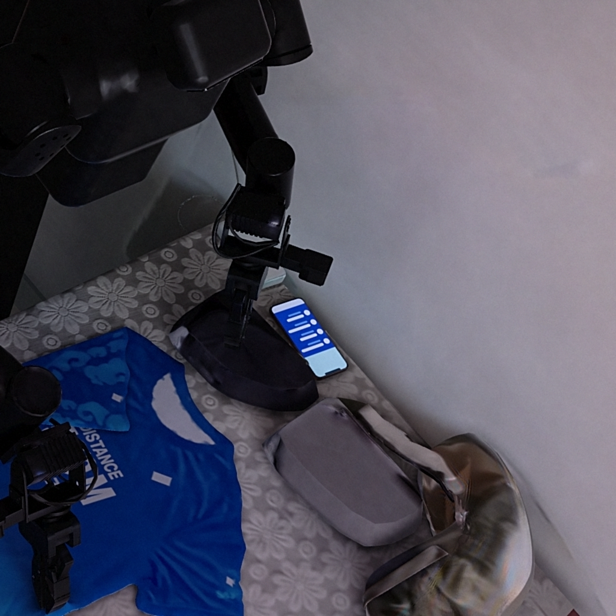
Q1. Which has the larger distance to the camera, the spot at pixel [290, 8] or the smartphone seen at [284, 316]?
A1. The smartphone seen at [284, 316]

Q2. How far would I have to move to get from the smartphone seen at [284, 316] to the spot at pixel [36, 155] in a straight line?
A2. 0.89 meters

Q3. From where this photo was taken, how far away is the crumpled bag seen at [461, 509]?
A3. 2.50 meters

